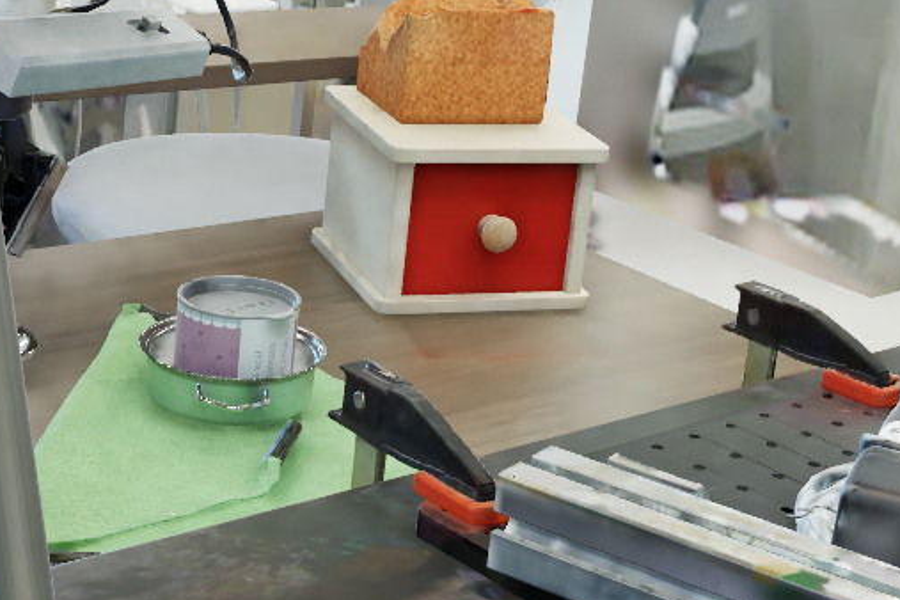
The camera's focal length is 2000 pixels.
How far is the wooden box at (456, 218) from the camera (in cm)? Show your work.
True span ~ 12.0 cm
Edge pixels: (447, 312), (466, 124)
Apparent span = sqrt((466 - 447)**2 + (312 - 124)**2) = 189 px
Depth = focal length * true span / apparent span = 2000 * 12.0 / 189 = 127.0 cm
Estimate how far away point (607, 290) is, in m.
1.35
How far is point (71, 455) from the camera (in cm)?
96.4
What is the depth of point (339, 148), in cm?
132.8
